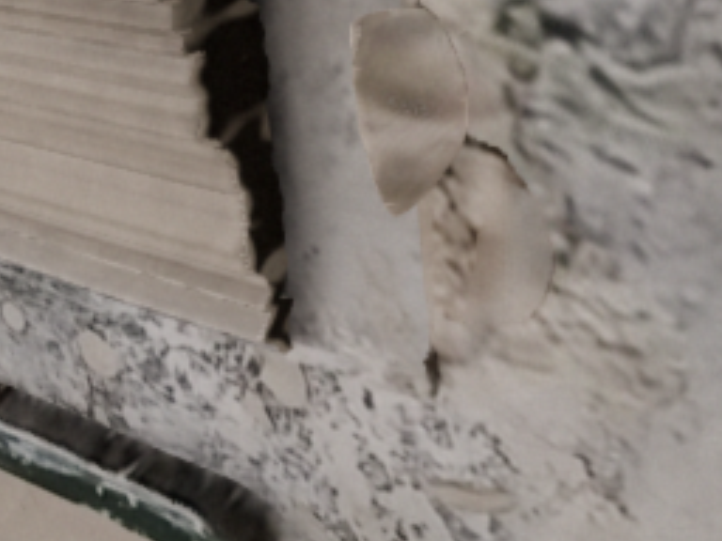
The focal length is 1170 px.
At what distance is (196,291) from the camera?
0.336m

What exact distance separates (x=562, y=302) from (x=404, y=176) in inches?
1.92

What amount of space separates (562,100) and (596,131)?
10mm

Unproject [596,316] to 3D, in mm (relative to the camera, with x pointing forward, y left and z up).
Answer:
(276, -56, -11)

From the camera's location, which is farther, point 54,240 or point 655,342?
point 54,240

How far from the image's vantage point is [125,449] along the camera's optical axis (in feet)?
1.352

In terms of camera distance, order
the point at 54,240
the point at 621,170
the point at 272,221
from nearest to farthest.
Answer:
the point at 621,170, the point at 272,221, the point at 54,240

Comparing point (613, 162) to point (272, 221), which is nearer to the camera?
point (613, 162)

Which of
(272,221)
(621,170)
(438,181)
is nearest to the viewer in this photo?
(621,170)

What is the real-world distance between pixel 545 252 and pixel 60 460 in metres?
0.217

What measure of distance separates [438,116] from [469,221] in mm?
31

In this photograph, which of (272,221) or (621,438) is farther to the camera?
(272,221)

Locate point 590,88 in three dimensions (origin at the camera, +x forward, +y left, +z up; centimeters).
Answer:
(25.0, -4.9, 3.9)

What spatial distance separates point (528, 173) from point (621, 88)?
0.033 metres

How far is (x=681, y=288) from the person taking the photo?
10.22 inches

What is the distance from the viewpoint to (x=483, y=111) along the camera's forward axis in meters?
0.268

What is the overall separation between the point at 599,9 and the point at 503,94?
32mm

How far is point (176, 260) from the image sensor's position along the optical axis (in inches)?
13.19

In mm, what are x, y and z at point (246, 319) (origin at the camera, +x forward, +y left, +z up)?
(324, 31, -14)

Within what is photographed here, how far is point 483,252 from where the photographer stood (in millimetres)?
287

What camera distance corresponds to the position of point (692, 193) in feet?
0.811

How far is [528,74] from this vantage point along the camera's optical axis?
25.7 cm

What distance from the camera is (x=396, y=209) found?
0.914ft
